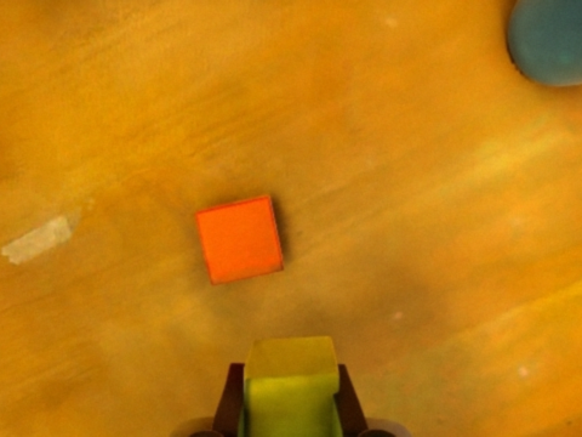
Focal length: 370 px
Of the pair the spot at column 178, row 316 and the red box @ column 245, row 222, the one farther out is the spot at column 178, row 316.
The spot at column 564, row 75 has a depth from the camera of 18.1 cm.
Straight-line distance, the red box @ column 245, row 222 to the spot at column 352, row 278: 7.4 cm.
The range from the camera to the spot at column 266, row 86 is 20.0 cm.
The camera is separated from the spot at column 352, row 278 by 21.4 cm.
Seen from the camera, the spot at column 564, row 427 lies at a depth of 22.8 cm.
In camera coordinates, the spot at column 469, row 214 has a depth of 21.2 cm.
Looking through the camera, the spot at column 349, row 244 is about 21.2 cm away.
